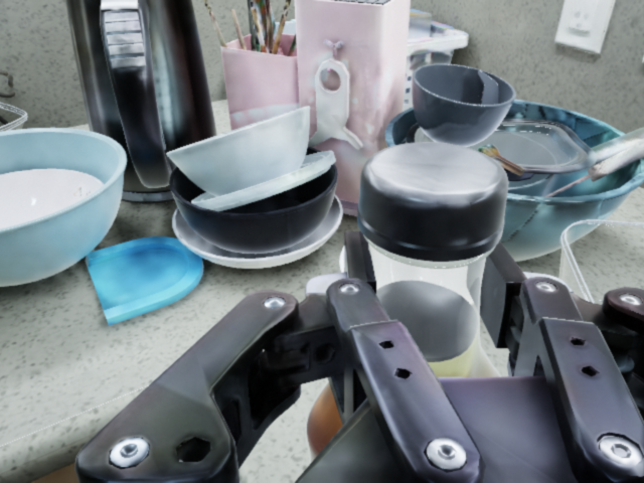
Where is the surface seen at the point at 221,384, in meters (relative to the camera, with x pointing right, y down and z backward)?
(-0.019, 0.027, -0.095)

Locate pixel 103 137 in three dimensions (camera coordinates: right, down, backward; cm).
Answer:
(-23.3, -11.1, -54.7)

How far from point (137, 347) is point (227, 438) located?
0.379 metres

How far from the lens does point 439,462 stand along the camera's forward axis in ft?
0.227

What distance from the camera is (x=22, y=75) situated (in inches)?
29.91

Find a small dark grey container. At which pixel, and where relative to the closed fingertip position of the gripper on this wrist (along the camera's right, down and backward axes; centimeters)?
(468,96), offset (13.5, -17.2, -39.5)

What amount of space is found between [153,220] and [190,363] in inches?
20.63

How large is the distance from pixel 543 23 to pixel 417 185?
712 mm

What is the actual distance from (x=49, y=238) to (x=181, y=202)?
112mm

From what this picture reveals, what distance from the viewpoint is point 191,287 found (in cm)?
48.4

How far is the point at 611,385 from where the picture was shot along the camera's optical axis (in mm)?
83

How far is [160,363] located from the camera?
1.356ft

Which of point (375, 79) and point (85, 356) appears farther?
point (375, 79)

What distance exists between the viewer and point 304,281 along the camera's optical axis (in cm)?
49.7

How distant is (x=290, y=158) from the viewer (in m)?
0.482

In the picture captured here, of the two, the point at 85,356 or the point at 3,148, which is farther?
the point at 3,148

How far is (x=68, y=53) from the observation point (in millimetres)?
775

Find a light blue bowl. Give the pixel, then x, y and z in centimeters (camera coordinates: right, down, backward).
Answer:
(6, 250), at (-25.2, 0.7, -41.6)

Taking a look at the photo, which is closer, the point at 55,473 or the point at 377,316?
the point at 377,316
